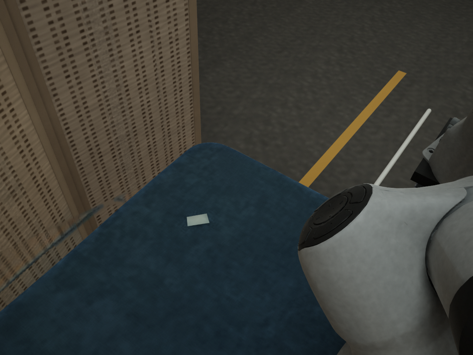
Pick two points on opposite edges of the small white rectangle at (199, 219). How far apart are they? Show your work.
Physical size ≈ 3.5 cm
Edge pixels: (187, 221), (207, 218)
Size in the image = √((207 - 187)² + (221 - 218)²) = 20 px
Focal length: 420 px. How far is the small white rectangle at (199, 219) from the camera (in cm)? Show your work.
Distance from the camera = focal length × physical size / size in the image = 420 × 3.5 / 20 = 73.5 cm
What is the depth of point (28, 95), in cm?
88.8
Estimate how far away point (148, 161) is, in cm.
134.3
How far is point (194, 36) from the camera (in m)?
1.20
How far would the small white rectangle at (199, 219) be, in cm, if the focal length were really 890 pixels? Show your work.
Distance from the camera = focal length × physical size / size in the image = 890 × 3.5 / 20 = 155.8 cm
